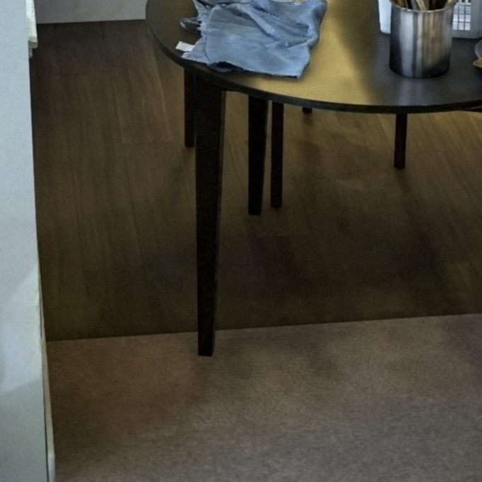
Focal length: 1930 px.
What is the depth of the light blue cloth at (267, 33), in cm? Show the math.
Physical size ≈ 30.9 cm
Opposite edges: (183, 27), (319, 37)
Size in pixels = √((319 - 183)² + (37 - 27)²) = 136 px
Distance = focal length × physical size / size in pixels = 1930 × 30.9 / 136 = 438.5 cm
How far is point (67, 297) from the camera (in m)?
4.74
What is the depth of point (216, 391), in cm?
436.4
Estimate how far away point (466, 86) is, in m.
4.05
